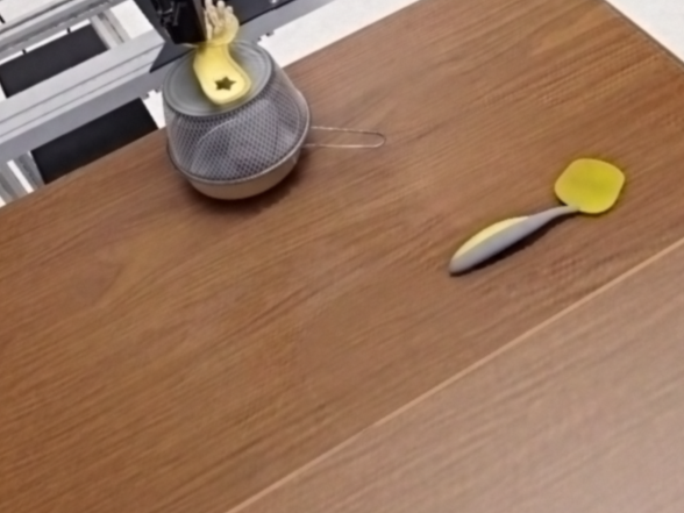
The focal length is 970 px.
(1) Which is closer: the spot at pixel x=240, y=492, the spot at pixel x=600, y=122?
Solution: spot at pixel x=240, y=492
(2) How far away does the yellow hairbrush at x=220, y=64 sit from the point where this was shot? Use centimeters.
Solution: 65.9
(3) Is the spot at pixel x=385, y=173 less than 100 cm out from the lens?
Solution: Yes.
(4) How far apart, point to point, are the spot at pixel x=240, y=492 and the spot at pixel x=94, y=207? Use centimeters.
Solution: 27.9
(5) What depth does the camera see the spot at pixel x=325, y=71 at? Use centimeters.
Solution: 80.1
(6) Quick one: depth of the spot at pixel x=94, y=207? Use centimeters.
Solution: 76.0
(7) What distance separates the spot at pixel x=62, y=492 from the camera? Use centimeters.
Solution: 61.5
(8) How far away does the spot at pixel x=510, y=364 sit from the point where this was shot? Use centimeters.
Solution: 44.8
